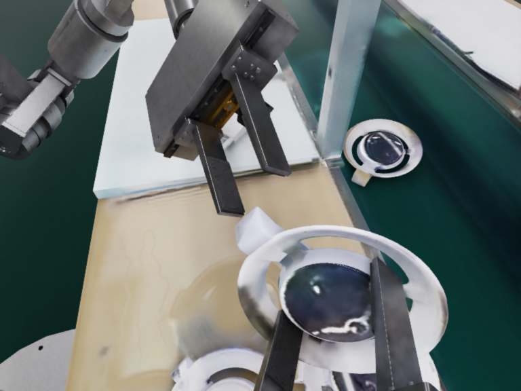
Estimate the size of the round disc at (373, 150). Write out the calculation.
Physical size ~ 13.7 cm
Edge pixels: (346, 159), (418, 137)
Size in the image = sqrt((418 - 346)**2 + (159 - 137)**2) = 75 px
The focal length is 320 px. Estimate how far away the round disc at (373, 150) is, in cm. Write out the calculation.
Depth = focal length * physical size / size in the image = 320 * 13.7 / 75 = 58.5 cm
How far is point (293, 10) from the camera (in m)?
1.028
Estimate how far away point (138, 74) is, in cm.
72.1
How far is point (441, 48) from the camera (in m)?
0.841
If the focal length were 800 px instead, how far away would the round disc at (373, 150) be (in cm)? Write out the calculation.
Depth = focal length * physical size / size in the image = 800 * 13.7 / 75 = 146.1 cm
